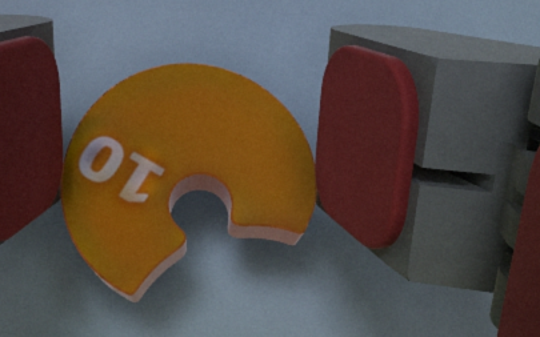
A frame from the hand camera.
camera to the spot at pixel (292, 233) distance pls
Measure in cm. 14 cm
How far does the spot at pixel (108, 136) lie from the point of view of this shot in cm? 14 cm
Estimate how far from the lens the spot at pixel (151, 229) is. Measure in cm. 14 cm
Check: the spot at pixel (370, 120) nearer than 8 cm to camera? no
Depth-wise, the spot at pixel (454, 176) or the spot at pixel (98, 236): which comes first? the spot at pixel (454, 176)
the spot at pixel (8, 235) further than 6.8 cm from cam yes
